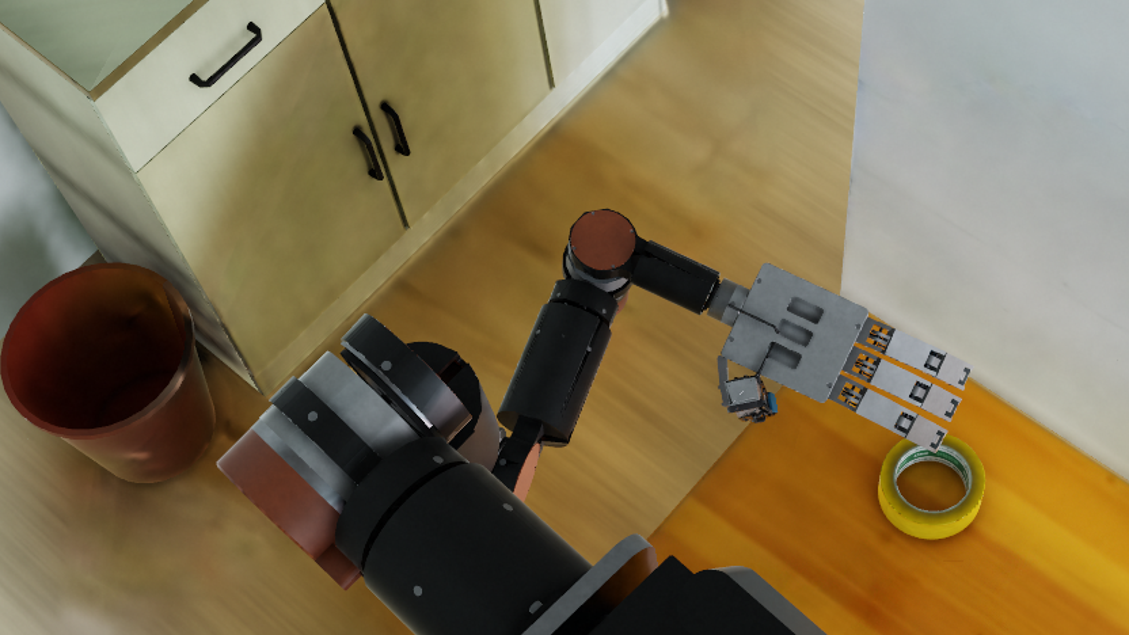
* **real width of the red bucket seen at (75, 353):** 0.35 metres
